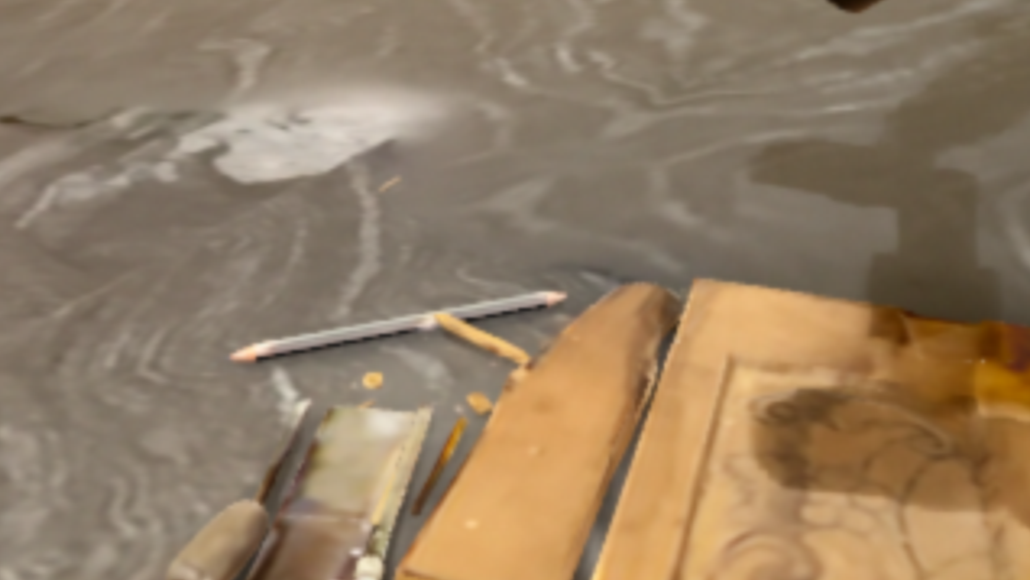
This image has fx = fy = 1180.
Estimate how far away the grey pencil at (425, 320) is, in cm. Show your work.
True size ≈ 17.7 cm
Edge pixels: (226, 358), (566, 295)
Size in the image = √((566 − 226)² + (358 − 295)²) = 346 px
Depth = focal length × true size ÷ size in the image = 1180 × 17.7 ÷ 346 = 60.4 cm
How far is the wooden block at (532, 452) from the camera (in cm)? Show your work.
True size ≈ 5.5 cm
Edge pixels: (483, 432), (608, 484)
Size in the image = √((608 − 483)² + (484 − 432)²) = 135 px
Depth = focal length × true size ÷ size in the image = 1180 × 5.5 ÷ 135 = 48.1 cm
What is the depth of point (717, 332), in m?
0.527
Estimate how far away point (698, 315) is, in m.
0.543
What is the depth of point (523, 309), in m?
0.609
